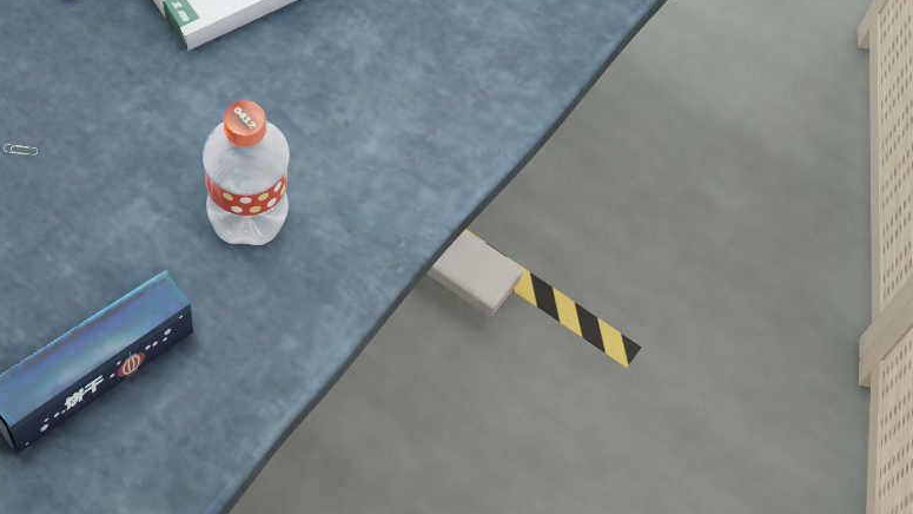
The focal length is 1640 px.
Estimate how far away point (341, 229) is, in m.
1.288
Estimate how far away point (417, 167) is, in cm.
131.4
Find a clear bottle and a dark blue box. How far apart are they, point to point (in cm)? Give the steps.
Clear bottle: pixel (246, 180), depth ≈ 118.1 cm
Dark blue box: pixel (14, 394), depth ≈ 116.0 cm
Difference in the image plane ≈ 22.2 cm
Depth difference = 118.1 - 116.0 = 2.1 cm
Total distance = √(difference in the image plane² + depth difference²) = √(22.2² + 2.1²) = 22.3 cm
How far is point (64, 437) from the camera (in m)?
1.204
